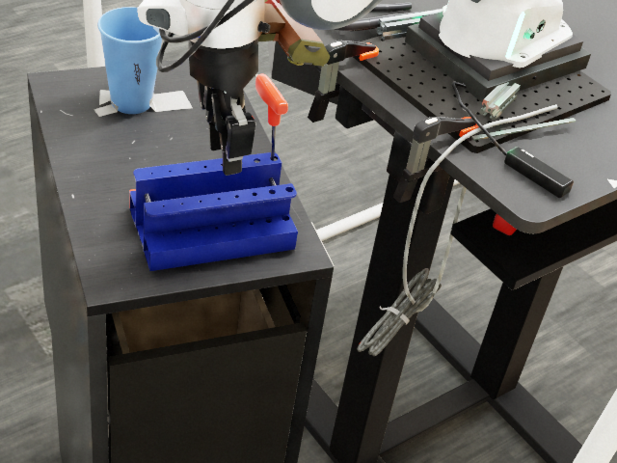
Query: What's the distance to the small cable hub at 520,163 from the camera position?
Result: 1.46m
Query: How far is the blue wrench holder at 171,228 from me, looking through this camera?
Result: 1.26m
Query: Give me the depth of the large blue cup at 129,51.
Result: 1.40m
Query: Depth reading at the red wrench at 277,108?
Result: 1.25m
